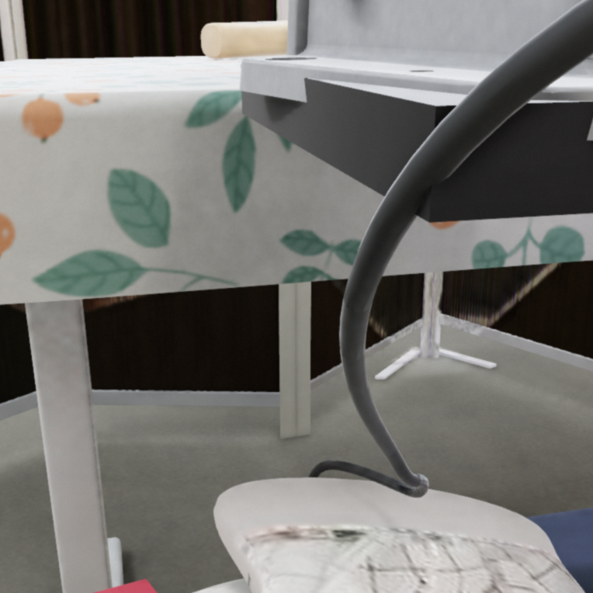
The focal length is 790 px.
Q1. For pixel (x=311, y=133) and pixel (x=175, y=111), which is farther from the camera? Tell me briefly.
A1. Pixel (x=175, y=111) is further away.

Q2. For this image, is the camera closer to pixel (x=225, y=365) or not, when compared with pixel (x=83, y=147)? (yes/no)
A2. No.

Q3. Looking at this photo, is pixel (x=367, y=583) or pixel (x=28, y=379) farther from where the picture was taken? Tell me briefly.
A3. I'd go with pixel (x=28, y=379).

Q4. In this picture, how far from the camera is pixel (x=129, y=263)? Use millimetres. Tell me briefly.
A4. Its depth is about 425 mm.

